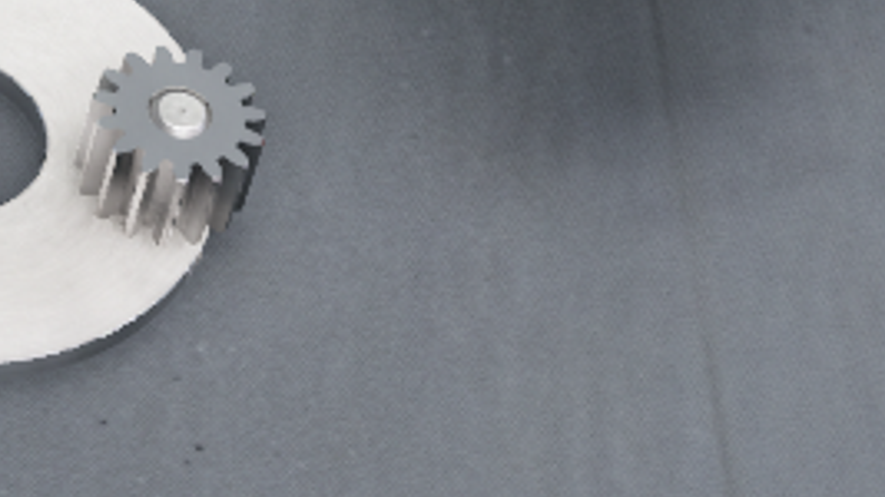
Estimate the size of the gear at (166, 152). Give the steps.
Real size ≈ 4.5 cm
Edge pixels: (141, 228), (201, 50)
Size in the image = √((201 − 141)² + (228 − 50)²) = 188 px
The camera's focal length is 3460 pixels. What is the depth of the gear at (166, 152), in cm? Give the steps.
Depth = focal length × real size / size in the image = 3460 × 4.5 / 188 = 82.8 cm
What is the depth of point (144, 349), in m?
0.81
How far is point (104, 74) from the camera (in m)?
0.82
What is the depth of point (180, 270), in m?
0.82
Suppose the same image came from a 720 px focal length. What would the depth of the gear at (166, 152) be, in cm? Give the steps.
Depth = focal length × real size / size in the image = 720 × 4.5 / 188 = 17.2 cm
